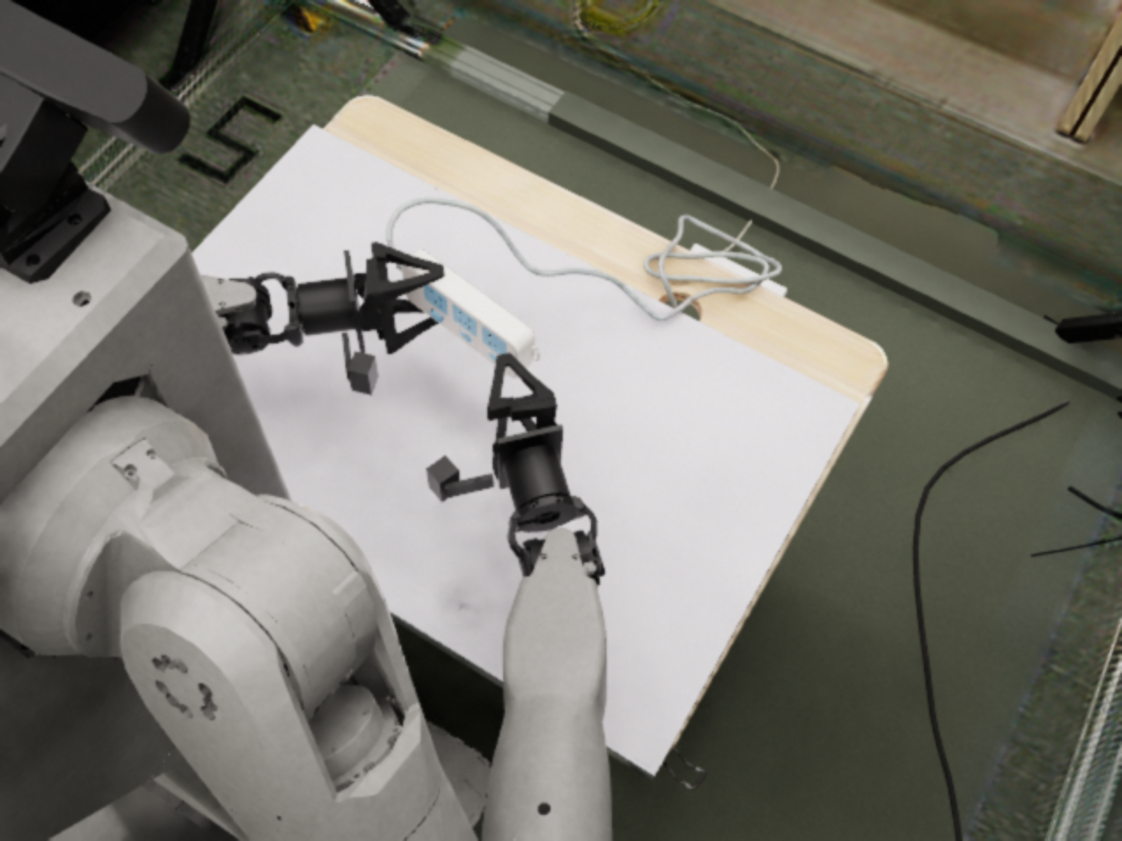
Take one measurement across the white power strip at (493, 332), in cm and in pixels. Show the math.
Physical size ≈ 13.8 cm
Endpoints: (427, 284), (532, 361)
Apparent size = √((532 − 427)² + (361 − 284)²) = 130 px
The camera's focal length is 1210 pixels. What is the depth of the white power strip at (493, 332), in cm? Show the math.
Depth = focal length × physical size / apparent size = 1210 × 13.8 / 130 = 128.4 cm
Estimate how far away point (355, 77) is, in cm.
254.9
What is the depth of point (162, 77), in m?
2.535
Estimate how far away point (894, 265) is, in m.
2.310
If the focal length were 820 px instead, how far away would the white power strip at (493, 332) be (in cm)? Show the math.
Depth = focal length × physical size / apparent size = 820 × 13.8 / 130 = 87.0 cm
